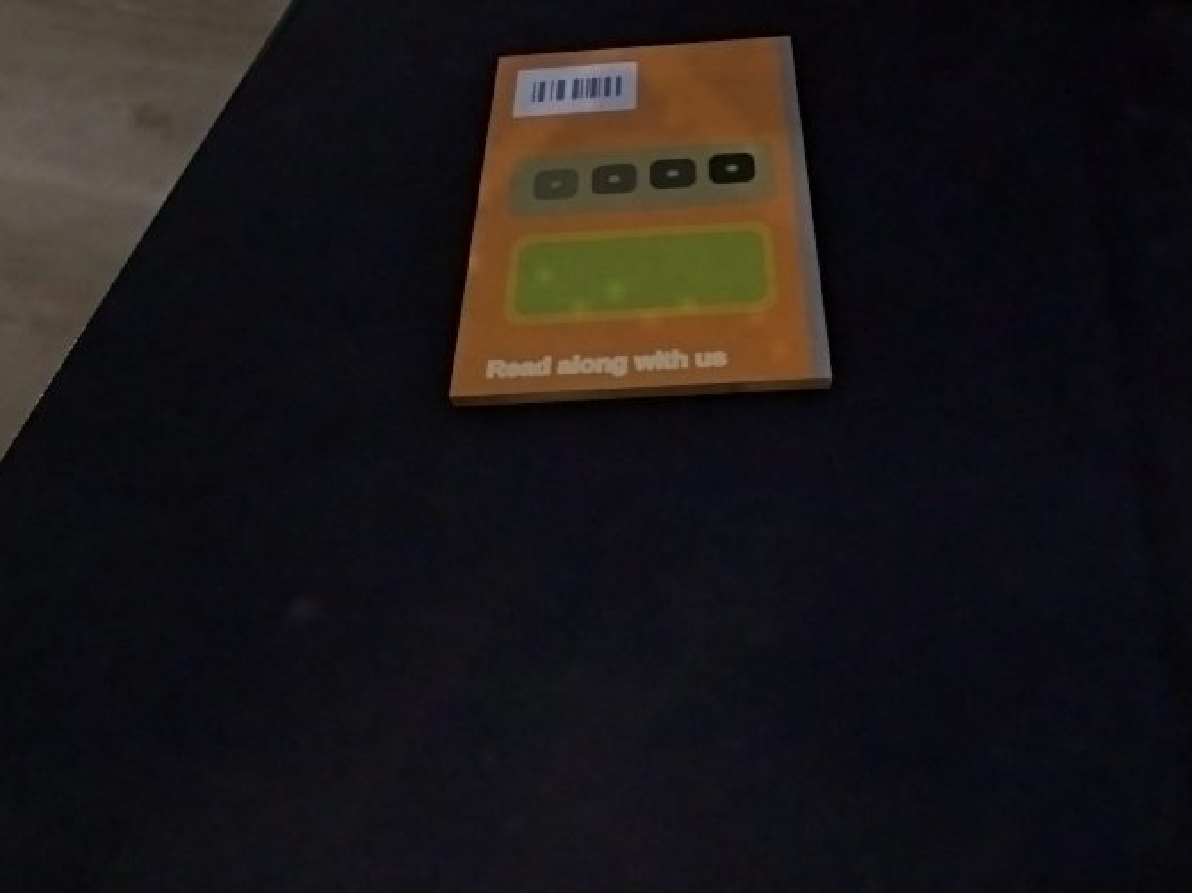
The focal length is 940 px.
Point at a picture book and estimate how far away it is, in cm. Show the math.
Pixel: (612, 182)
Endpoints: (474, 228), (812, 211)
Apparent span = √((812 − 474)² + (228 − 211)²) = 338 px
Real span ≈ 14.0 cm
Distance from the camera = focal length × real span / apparent span = 940 × 14.0 / 338 = 38.9 cm
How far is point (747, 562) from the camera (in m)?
0.309
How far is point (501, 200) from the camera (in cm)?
40.0
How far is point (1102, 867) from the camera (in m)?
0.253
